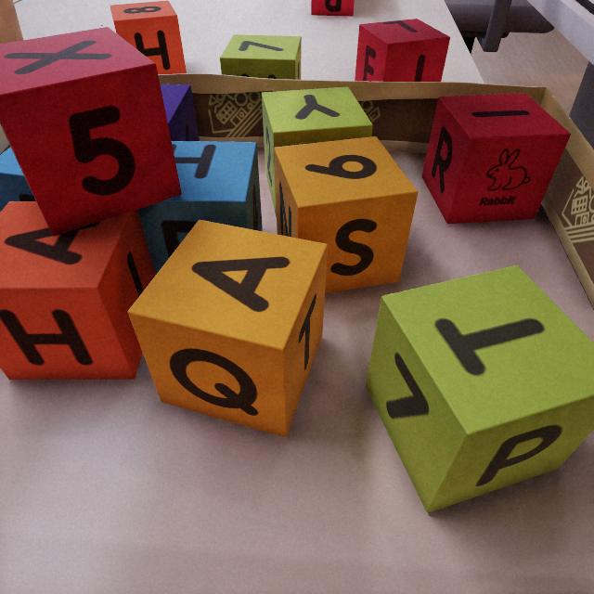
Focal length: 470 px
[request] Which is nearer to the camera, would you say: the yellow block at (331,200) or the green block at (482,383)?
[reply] green block
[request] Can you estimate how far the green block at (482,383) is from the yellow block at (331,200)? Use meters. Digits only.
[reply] 0.093
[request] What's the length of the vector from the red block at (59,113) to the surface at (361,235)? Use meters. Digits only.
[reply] 0.118
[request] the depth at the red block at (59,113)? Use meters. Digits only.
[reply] 0.145
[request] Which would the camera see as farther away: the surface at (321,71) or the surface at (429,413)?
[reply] surface at (321,71)
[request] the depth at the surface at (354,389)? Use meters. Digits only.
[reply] 0.181
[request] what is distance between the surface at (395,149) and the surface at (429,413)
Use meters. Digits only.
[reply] 0.228
